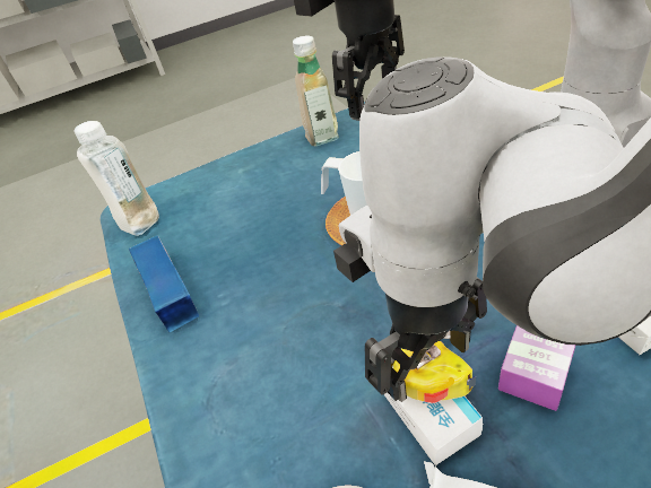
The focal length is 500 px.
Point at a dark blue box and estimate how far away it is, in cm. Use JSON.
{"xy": [168, 284], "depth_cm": 71.3}
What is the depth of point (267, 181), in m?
0.954
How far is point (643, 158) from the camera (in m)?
0.222
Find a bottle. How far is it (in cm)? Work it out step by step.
Location: (309, 85)
Edge pixels: (304, 56), (324, 143)
Apparent size = √((324 - 304)² + (143 - 56)²) = 89 px
Real size ≈ 17.6 cm
Distance from the camera = focal length × real size / apparent size = 500 × 17.6 / 89 = 98.9 cm
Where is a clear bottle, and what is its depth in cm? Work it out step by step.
Location: (129, 189)
Edge pixels: (95, 142), (147, 229)
Apparent size = √((147 - 95)² + (229 - 142)²) = 101 px
Real size ≈ 17.4 cm
Distance from the camera = focal length × real size / apparent size = 500 × 17.4 / 101 = 86.1 cm
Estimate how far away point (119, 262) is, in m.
0.842
